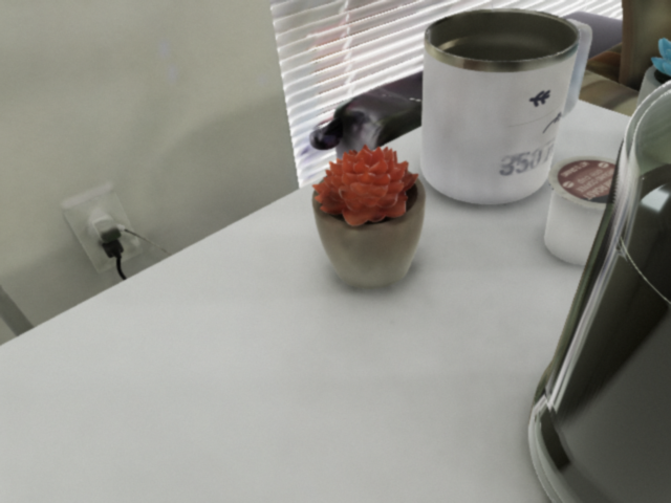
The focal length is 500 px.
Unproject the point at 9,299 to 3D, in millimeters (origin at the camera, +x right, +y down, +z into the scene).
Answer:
(-255, 37, 395)

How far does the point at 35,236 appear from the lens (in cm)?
65.7

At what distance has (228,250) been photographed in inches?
12.80

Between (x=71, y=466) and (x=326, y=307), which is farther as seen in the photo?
(x=326, y=307)

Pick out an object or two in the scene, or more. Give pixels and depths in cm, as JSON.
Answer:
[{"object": "white mug", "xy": [522, 80], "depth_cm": 27.3}, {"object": "potted red succulent", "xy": [371, 195], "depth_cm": 25.1}]

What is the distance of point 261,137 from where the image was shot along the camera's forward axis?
0.799 metres

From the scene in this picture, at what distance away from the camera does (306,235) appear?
0.330 meters

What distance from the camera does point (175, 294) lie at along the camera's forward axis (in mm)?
300

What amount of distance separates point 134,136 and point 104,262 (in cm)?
19.3

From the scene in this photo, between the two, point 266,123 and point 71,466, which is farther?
point 266,123

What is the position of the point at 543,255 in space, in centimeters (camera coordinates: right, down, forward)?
(12.3, 0.2, 29.7)

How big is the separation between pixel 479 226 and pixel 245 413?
18.3 centimetres

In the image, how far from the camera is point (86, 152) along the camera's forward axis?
0.644 metres

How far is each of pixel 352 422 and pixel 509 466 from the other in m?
0.069

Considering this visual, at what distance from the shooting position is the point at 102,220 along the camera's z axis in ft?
2.250

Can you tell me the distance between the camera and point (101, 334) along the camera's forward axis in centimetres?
28.2

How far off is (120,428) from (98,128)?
1.660 ft
